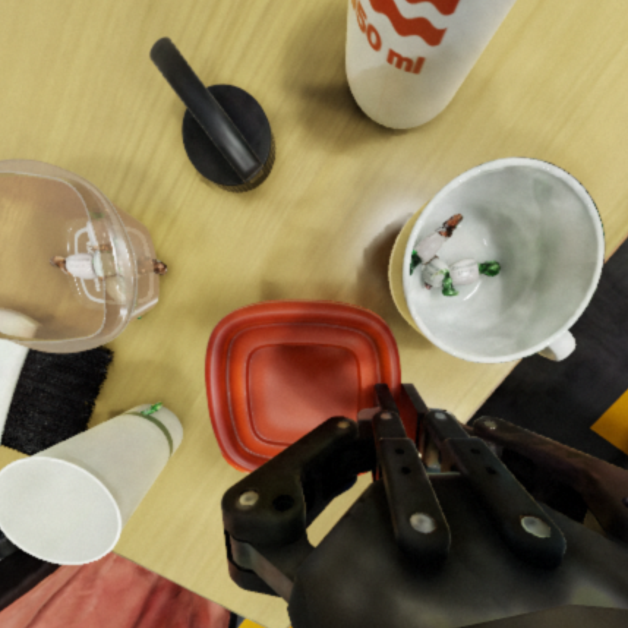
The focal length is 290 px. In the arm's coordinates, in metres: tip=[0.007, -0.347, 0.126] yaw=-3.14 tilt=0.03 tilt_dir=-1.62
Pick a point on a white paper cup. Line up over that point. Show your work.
White paper cup: pixel (56, 486)
Where the gripper would land: (369, 349)
Error right in the image ≈ -0.259 m
Error up in the image ≈ -0.097 m
Image right, in the arm's axes = (cos(yaw), sin(yaw)) = (cos(-3.14), sin(-3.14)) = (-1.000, -0.002)
Image up, in the arm's axes = (-sin(yaw), cos(yaw)) = (0.002, -1.000)
Move = error right * image right + error up * image up = -0.259 * (-1.000, -0.002) + (-0.097) * (0.002, -1.000) = (0.259, 0.098) m
New position = tip + move = (0.007, -0.347) + (0.259, 0.098) = (0.266, -0.249) m
Distance to move = sqrt(0.259^2 + 0.098^2) = 0.277 m
Already lined up (within 0.02 m)? 0.277 >= 0.02, so no
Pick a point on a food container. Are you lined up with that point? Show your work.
Food container: pixel (10, 284)
Where the gripper would land: (369, 349)
Error right in the image ≈ -0.284 m
Error up in the image ≈ 0.062 m
Image right, in the arm's axes = (cos(yaw), sin(yaw)) = (cos(-3.14), sin(-3.14)) = (-1.000, -0.002)
Image up, in the arm's axes = (-sin(yaw), cos(yaw)) = (0.002, -1.000)
Move = error right * image right + error up * image up = -0.284 * (-1.000, -0.002) + 0.062 * (0.002, -1.000) = (0.284, -0.061) m
New position = tip + move = (0.007, -0.347) + (0.284, -0.061) = (0.291, -0.408) m
Distance to move = sqrt(0.284^2 + (-0.061)^2) = 0.290 m
Lined up (within 0.02 m)? 0.290 >= 0.02, so no
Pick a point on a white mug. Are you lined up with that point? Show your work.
White mug: pixel (533, 309)
Where the gripper would land: (369, 349)
Error right in the image ≈ 0.114 m
Error up in the image ≈ 0.046 m
Image right, in the arm's axes = (cos(yaw), sin(yaw)) = (cos(-3.14), sin(-3.14)) = (-1.000, -0.002)
Image up, in the arm's axes = (-sin(yaw), cos(yaw)) = (0.002, -1.000)
Move = error right * image right + error up * image up = 0.114 * (-1.000, -0.002) + 0.046 * (0.002, -1.000) = (-0.114, -0.046) m
New position = tip + move = (0.007, -0.347) + (-0.114, -0.046) = (-0.107, -0.393) m
Distance to move = sqrt((-0.114)^2 + (-0.046)^2) = 0.123 m
Lined up (within 0.02 m)? 0.123 >= 0.02, so no
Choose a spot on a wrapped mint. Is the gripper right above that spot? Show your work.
Wrapped mint: pixel (79, 261)
Where the gripper would land: (369, 349)
Error right in the image ≈ -0.251 m
Error up in the image ≈ 0.081 m
Image right, in the arm's axes = (cos(yaw), sin(yaw)) = (cos(-3.14), sin(-3.14)) = (-1.000, -0.002)
Image up, in the arm's axes = (-sin(yaw), cos(yaw)) = (0.002, -1.000)
Move = error right * image right + error up * image up = -0.251 * (-1.000, -0.002) + 0.081 * (0.002, -1.000) = (0.251, -0.080) m
New position = tip + move = (0.007, -0.347) + (0.251, -0.080) = (0.258, -0.427) m
Distance to move = sqrt(0.251^2 + (-0.080)^2) = 0.263 m
Lined up (within 0.02 m)? 0.263 >= 0.02, so no
